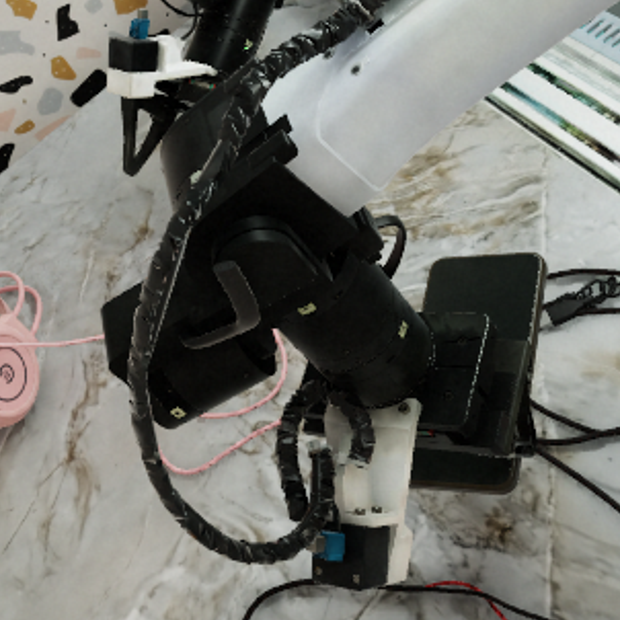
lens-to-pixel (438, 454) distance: 0.615 meters
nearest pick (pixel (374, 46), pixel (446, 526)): Pixel (374, 46)
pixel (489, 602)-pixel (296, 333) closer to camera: Pixel (296, 333)
